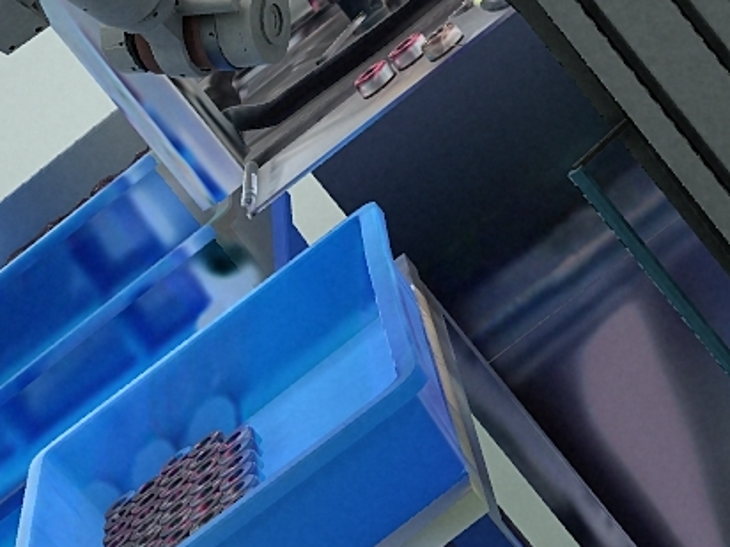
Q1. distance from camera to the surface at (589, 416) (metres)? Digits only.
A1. 2.77

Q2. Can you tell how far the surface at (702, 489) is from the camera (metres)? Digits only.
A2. 2.79

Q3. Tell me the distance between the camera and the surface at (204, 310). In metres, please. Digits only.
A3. 2.79

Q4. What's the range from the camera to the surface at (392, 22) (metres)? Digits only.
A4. 2.70

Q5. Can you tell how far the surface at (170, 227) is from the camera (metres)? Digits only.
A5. 2.77

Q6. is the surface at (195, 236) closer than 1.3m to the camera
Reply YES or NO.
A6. NO

